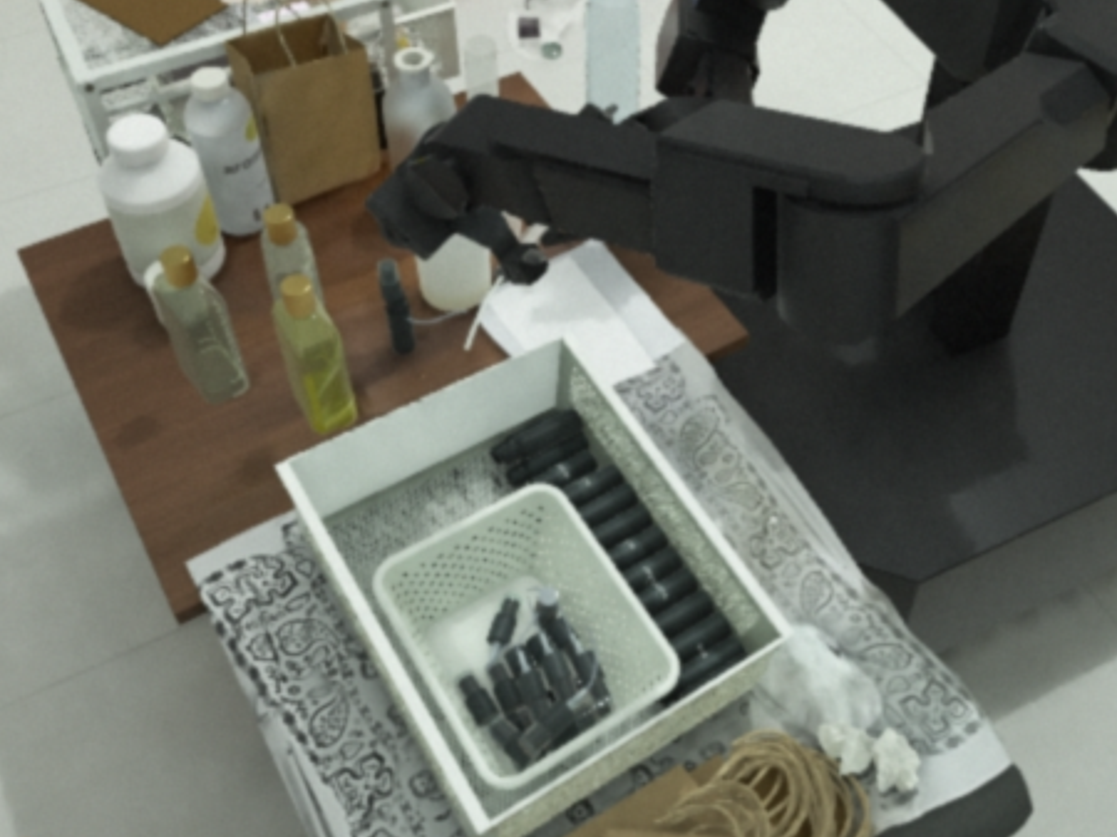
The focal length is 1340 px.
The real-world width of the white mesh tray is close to 28 centimetres.
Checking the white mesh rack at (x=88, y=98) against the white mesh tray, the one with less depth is the white mesh tray.
